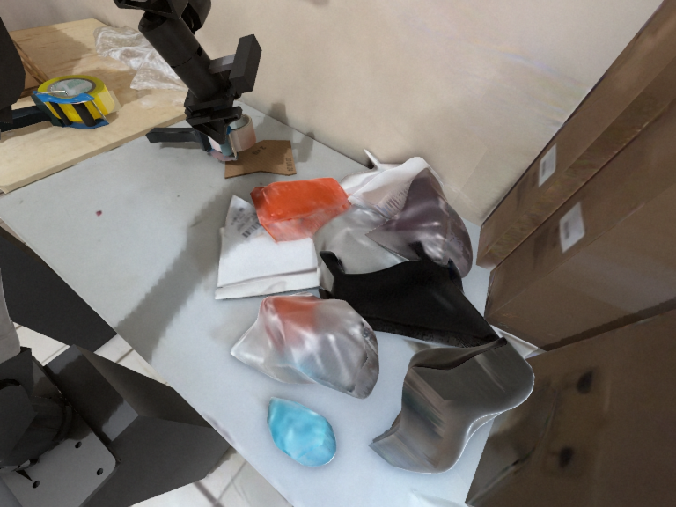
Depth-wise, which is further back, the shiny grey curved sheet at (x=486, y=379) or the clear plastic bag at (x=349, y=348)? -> The clear plastic bag
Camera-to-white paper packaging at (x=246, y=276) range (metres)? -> 0.45 m
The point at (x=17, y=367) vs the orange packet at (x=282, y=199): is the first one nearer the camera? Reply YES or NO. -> YES
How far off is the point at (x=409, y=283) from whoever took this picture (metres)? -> 0.43 m
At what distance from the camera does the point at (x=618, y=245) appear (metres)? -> 0.28 m
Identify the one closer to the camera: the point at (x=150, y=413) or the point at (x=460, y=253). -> The point at (x=150, y=413)
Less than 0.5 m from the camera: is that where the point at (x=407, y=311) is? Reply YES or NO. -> YES
